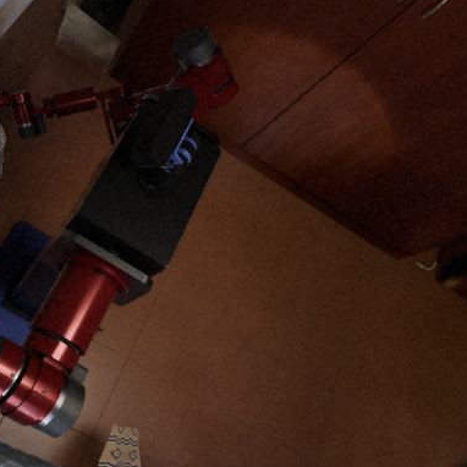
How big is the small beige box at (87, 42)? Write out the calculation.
True size ≈ 25.4 cm
Opposite edges: (61, 22), (111, 60)
Size in pixels = √((111 − 61)² + (60 − 22)²) = 63 px
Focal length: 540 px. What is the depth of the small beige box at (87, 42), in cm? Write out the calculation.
Depth = focal length × true size ÷ size in pixels = 540 × 25.4 ÷ 63 = 217.7 cm
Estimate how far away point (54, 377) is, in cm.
86.4
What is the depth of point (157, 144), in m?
0.802
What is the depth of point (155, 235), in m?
0.947
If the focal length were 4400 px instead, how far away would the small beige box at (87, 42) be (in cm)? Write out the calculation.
Depth = focal length × true size ÷ size in pixels = 4400 × 25.4 ÷ 63 = 1774.0 cm
